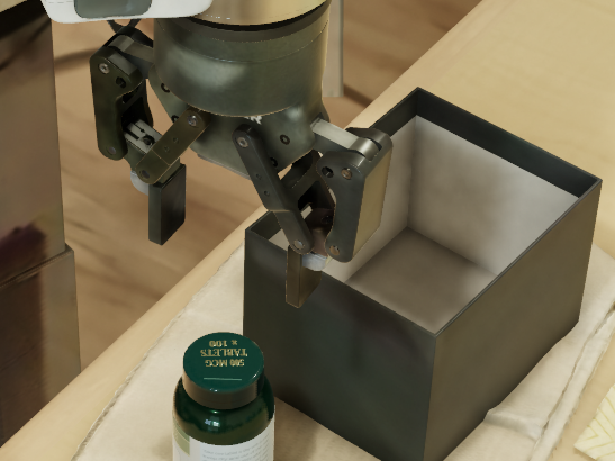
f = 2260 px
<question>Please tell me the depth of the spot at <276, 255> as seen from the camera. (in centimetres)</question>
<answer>114.1</answer>
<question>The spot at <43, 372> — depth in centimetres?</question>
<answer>185.8</answer>
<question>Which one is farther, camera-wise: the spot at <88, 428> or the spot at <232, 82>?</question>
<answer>spot at <88, 428></answer>
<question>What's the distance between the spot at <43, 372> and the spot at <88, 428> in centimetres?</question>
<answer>66.6</answer>
